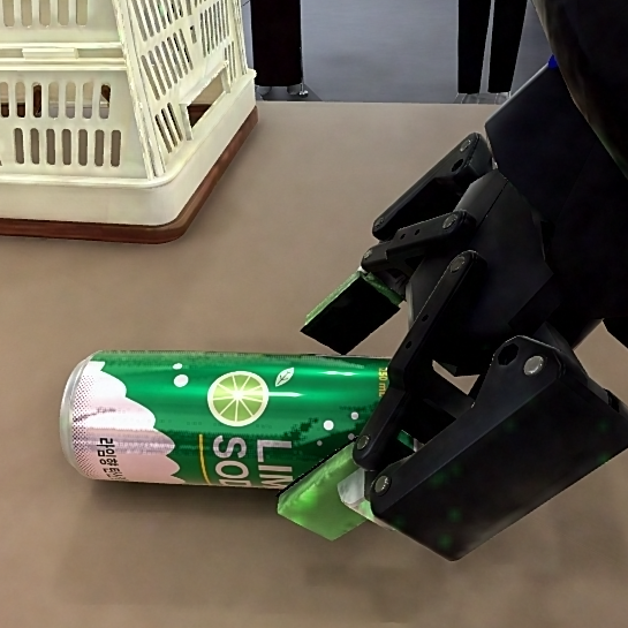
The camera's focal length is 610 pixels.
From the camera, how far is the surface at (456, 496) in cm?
About 14.0cm
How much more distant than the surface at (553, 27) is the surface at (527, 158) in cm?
About 6.7cm
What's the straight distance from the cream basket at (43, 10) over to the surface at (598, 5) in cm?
About 62.1cm
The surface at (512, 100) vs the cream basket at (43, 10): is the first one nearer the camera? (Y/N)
Y
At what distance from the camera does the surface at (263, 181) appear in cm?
About 48.2cm
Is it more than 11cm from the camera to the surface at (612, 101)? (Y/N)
N
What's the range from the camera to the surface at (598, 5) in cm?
About 7.4cm
